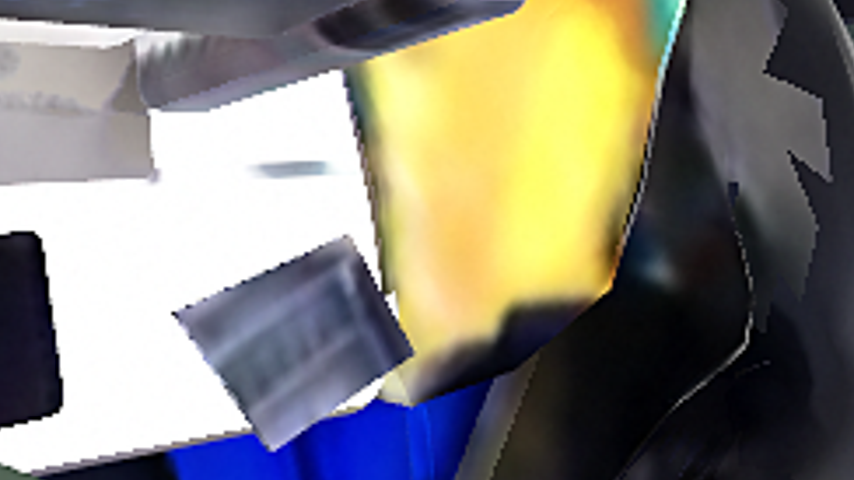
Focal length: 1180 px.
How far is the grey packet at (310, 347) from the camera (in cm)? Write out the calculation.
Physical span ≈ 7.7 cm
Edge pixels: (261, 273), (346, 401)
Span in pixels = sqrt((346 - 261)^2 + (401 - 273)^2) = 154 px
Distance from the camera = focal length * physical span / span in pixels = 1180 * 7.7 / 154 = 59.0 cm
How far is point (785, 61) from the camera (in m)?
1.036
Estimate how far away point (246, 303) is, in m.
0.548
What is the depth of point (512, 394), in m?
0.882
